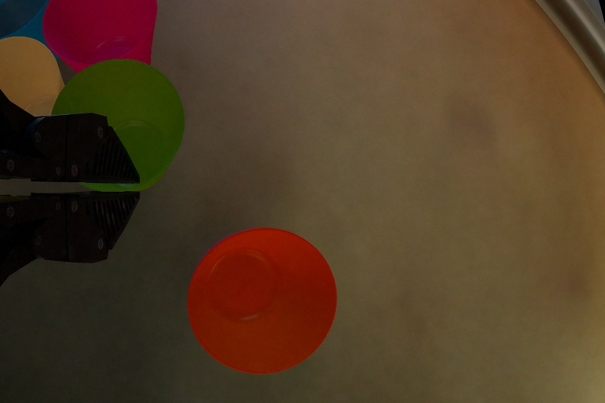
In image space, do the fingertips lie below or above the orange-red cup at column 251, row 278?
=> The fingertips appear above the orange-red cup at column 251, row 278 in the image.
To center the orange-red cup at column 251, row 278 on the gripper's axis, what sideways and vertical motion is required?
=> Adjust 2.7 in right and 2.6 in down.
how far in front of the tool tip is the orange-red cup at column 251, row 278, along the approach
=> The orange-red cup at column 251, row 278: 2.9 in.
